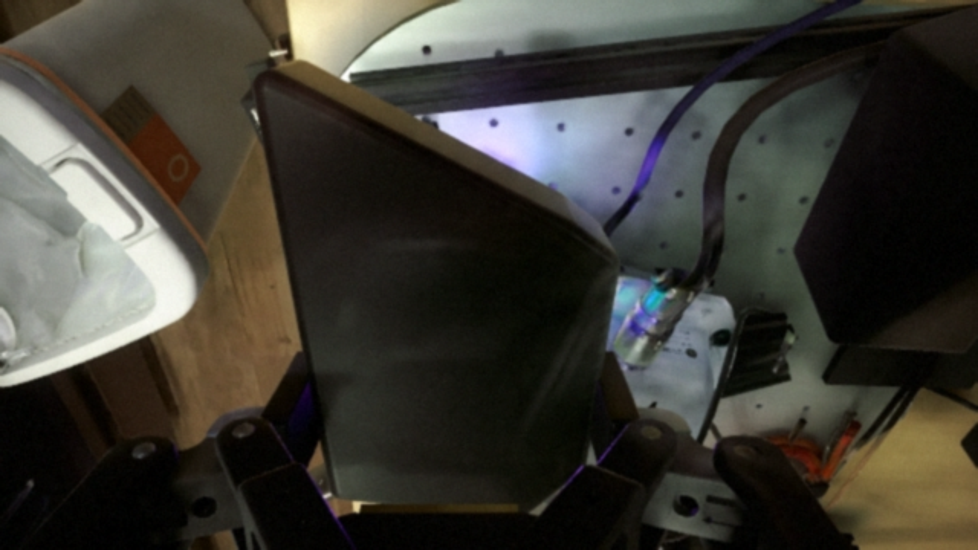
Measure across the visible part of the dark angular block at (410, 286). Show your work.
Physical span ≈ 7.8 cm
Endpoints: (295, 309), (612, 248)
Span in the image = √((612 - 295)² + (309 - 248)²) = 323 px
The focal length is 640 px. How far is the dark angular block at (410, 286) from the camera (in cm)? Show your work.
Depth = focal length · physical span / span in the image = 640 · 7.8 / 323 = 15.5 cm
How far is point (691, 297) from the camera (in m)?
0.303
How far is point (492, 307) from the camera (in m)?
0.155
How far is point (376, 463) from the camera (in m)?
0.173
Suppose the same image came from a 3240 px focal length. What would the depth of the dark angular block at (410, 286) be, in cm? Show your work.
Depth = focal length · physical span / span in the image = 3240 · 7.8 / 323 = 78.2 cm
